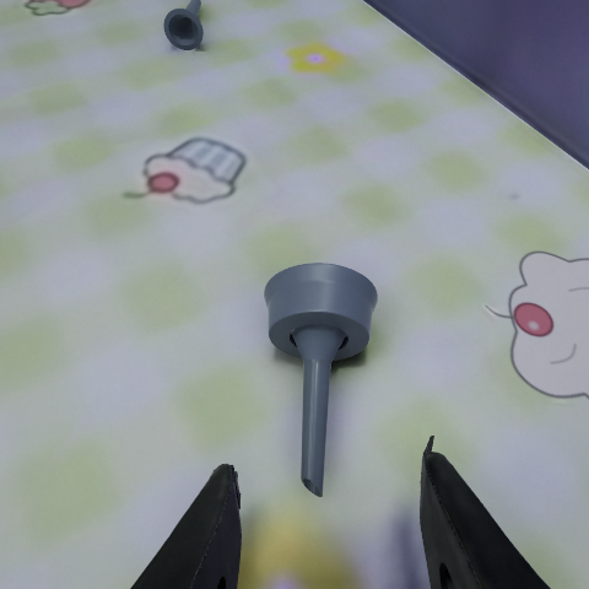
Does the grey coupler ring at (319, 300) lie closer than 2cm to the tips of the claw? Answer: no
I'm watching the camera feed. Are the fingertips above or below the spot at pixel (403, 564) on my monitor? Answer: above
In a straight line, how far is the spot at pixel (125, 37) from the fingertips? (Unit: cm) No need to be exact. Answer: 27
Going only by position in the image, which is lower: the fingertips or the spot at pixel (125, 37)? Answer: the fingertips
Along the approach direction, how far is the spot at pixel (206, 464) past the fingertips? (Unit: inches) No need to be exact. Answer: 1
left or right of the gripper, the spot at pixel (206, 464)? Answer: left
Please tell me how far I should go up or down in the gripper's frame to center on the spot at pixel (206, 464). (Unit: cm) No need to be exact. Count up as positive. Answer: -3
